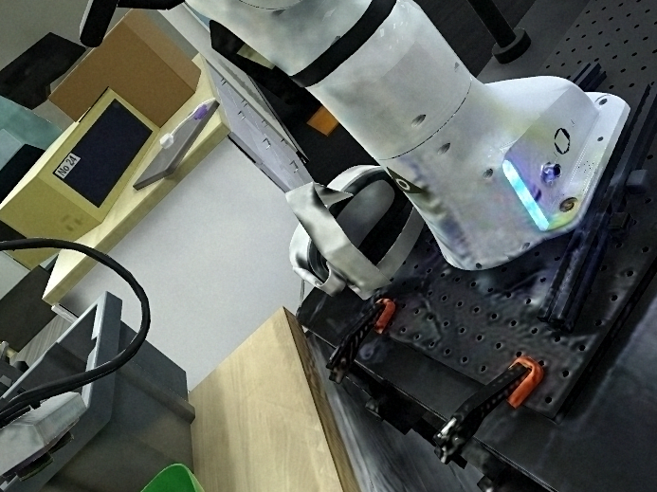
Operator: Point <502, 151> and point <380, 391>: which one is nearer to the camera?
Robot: point <502, 151>
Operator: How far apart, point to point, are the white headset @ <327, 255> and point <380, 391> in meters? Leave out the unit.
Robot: 0.171
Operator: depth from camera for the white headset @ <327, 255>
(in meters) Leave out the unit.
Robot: 0.663
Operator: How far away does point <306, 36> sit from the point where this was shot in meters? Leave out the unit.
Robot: 0.483
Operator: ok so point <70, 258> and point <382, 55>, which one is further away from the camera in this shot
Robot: point <70, 258>
